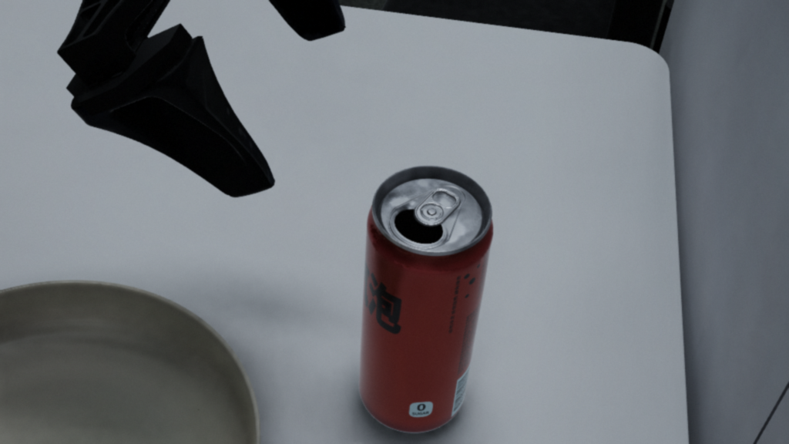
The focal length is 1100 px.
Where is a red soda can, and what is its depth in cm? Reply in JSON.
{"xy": [414, 235], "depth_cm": 54.4}
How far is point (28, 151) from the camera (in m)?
0.710
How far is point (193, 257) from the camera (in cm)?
65.7
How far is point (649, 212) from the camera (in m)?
0.702
